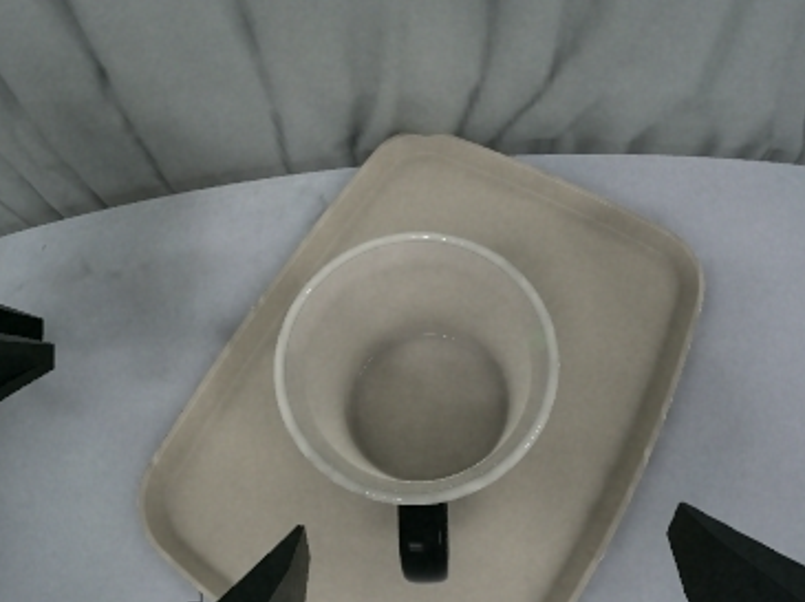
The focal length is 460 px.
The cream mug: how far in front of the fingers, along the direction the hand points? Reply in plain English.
Projected onto the approach axis, the distance from the fingertips to the cream mug comes to 105 mm.
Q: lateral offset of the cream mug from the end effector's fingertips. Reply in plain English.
To line the gripper up with the cream mug, it needs to move 23 mm to the left.
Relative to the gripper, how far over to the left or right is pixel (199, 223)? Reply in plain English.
For the fingers to line up with pixel (199, 223), the hand should shift 142 mm to the left.
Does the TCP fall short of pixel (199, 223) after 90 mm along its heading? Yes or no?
Yes
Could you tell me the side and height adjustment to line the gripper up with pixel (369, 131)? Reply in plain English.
The sideways and vertical offset from the gripper's axis to pixel (369, 131) is 41 mm to the left and 97 mm up.
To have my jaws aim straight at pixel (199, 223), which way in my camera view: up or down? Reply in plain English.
To face pixel (199, 223) head-on, the arm should shift in its camera frame up.
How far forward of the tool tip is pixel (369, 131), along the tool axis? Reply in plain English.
The forward distance from the fingertips along the gripper's axis to pixel (369, 131) is 186 mm.
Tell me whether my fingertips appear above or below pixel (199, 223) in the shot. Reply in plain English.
The fingertips appear below pixel (199, 223) in the shot.
